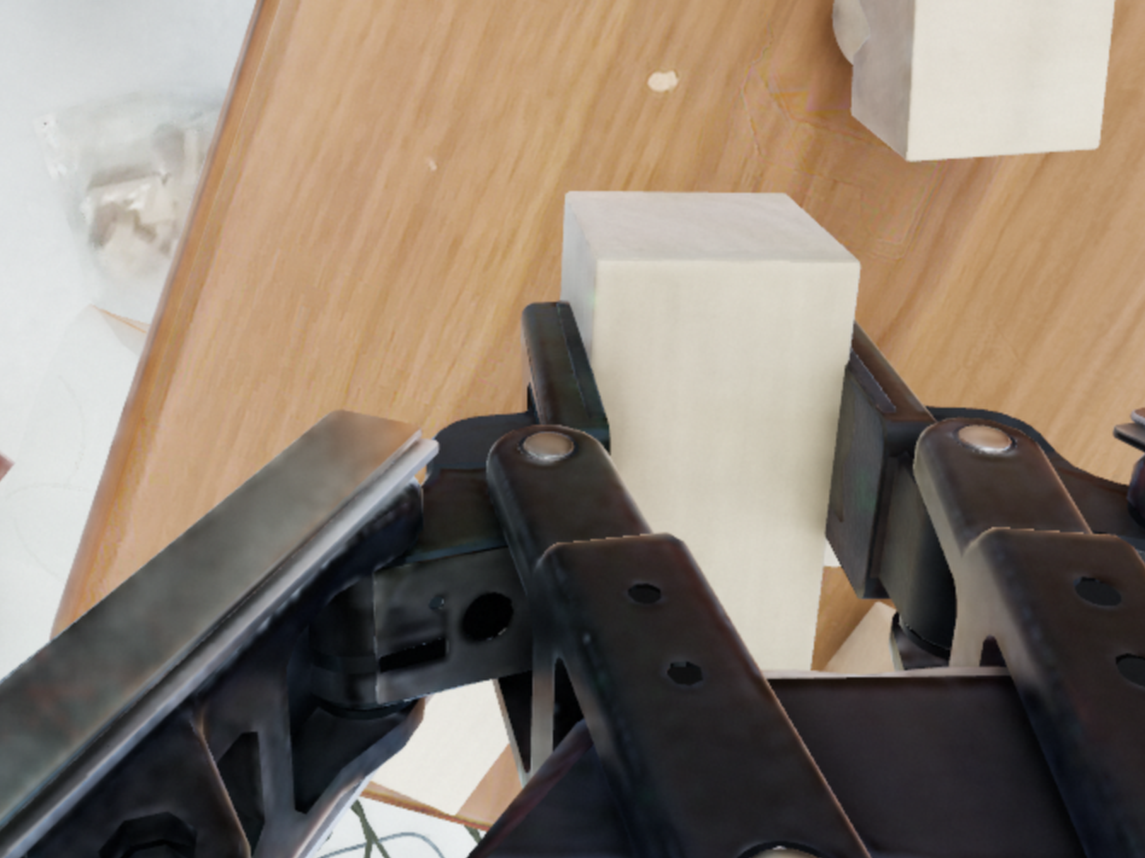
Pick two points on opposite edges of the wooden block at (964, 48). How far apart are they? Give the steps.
True size ≈ 3.8 cm
Edges: (858, 48), (1109, 48)
Size in pixels = 1109 − 858 = 251 px
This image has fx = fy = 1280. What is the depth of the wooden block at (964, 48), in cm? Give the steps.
Depth = focal length × true size ÷ size in pixels = 1280 × 3.8 ÷ 251 = 19.4 cm
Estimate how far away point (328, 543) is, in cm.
10.5
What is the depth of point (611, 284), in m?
0.141
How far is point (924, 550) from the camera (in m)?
0.126
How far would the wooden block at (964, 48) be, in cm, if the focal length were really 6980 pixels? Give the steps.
Depth = focal length × true size ÷ size in pixels = 6980 × 3.8 ÷ 251 = 105.7 cm
